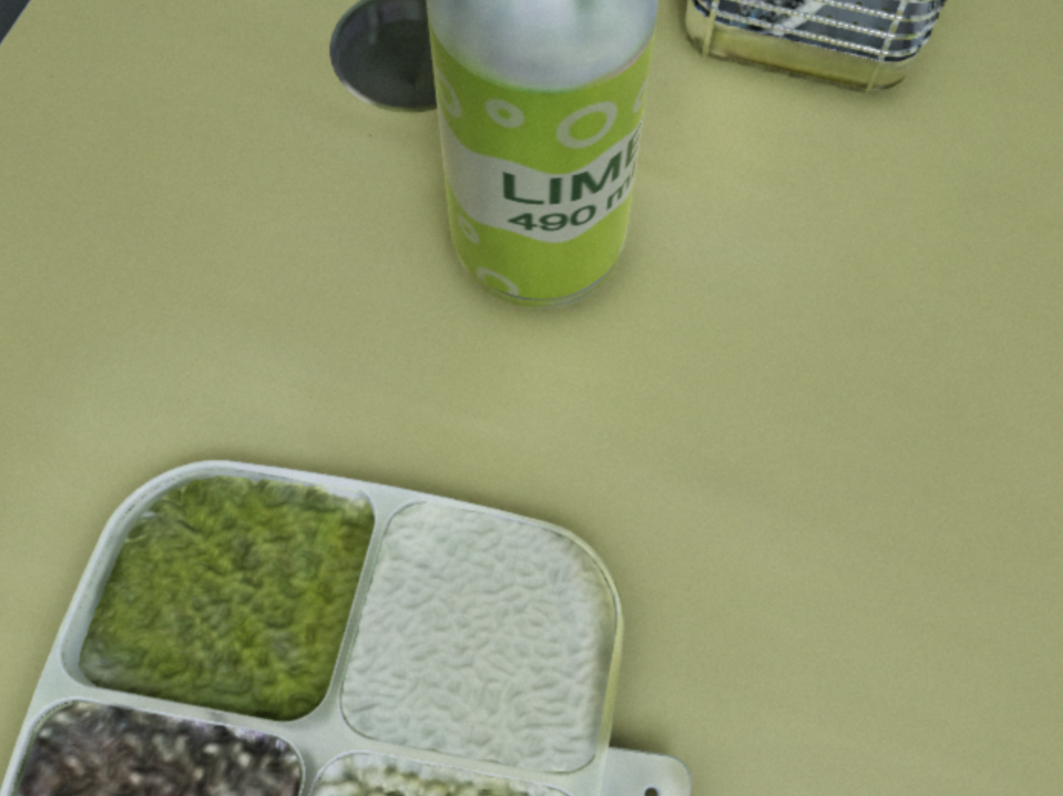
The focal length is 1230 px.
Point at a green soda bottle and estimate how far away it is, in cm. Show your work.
Location: (545, 105)
Edges: (435, 95), (645, 95)
Span in the image = 645 − 435 = 210 px
Actual span ≈ 6.2 cm
Distance from the camera = focal length × actual span ÷ span in the image = 1230 × 6.2 ÷ 210 = 36.3 cm
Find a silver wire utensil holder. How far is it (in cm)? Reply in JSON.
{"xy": [847, 57], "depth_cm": 49.3}
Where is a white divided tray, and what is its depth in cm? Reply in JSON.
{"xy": [393, 781], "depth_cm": 36.5}
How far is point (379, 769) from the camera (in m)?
0.366
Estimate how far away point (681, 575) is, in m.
0.422
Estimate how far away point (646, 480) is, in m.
0.435
